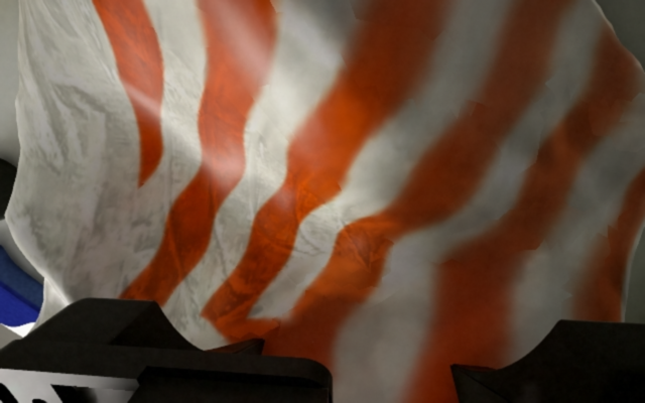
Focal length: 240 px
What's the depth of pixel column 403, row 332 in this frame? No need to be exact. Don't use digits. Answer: Ten centimetres
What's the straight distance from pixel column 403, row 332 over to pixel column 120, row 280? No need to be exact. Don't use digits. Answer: Fourteen centimetres
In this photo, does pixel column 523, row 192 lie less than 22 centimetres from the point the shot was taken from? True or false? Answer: True
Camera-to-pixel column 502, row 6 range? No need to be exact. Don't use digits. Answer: Seven centimetres
